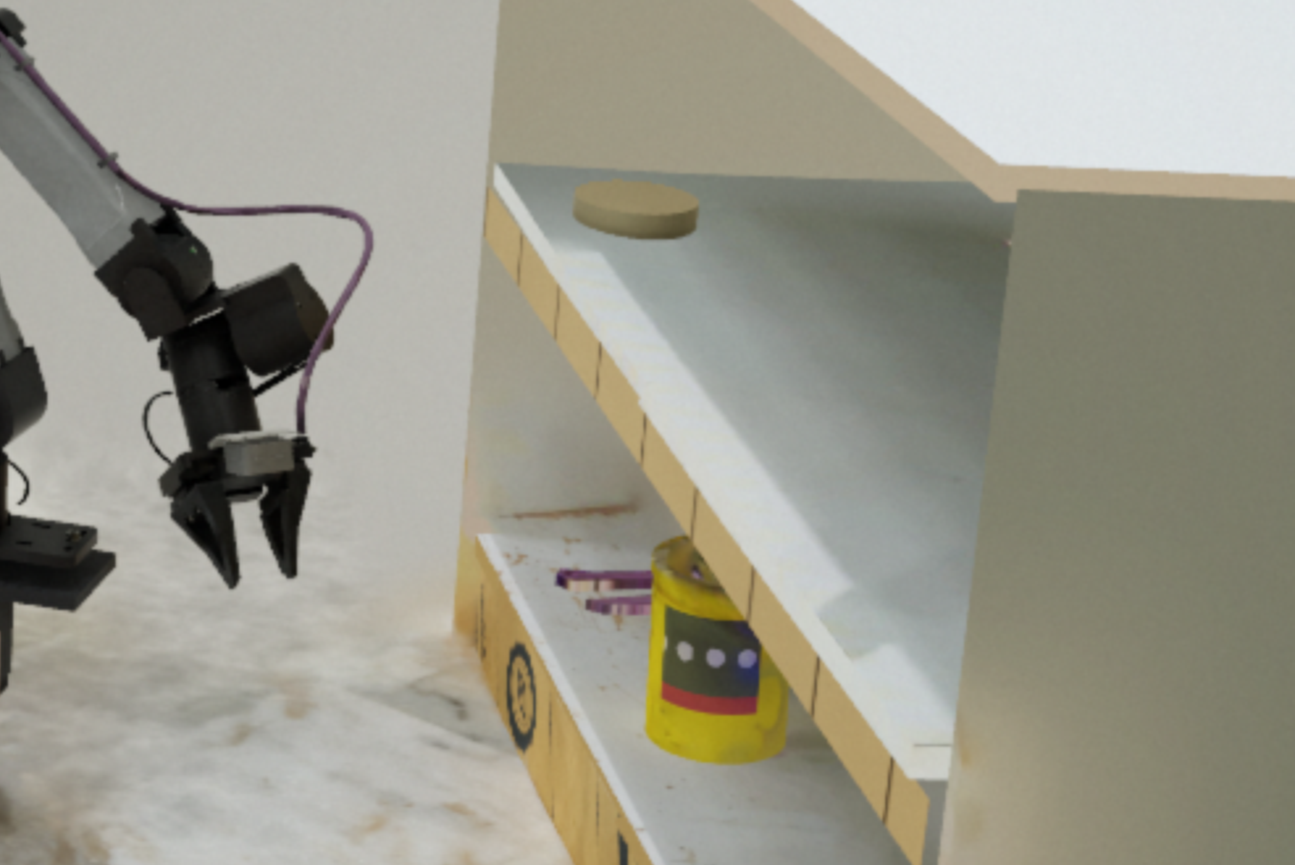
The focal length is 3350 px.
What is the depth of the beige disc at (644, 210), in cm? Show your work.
Real size ≈ 9.9 cm
Edges: (573, 204), (698, 215)
Size in pixels = √((698 − 573)² + (215 − 204)²) = 125 px
Distance from the camera = focal length × real size ÷ size in pixels = 3350 × 9.9 ÷ 125 = 265.3 cm
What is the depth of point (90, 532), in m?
2.688
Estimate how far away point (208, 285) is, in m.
2.606
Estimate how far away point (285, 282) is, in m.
2.540
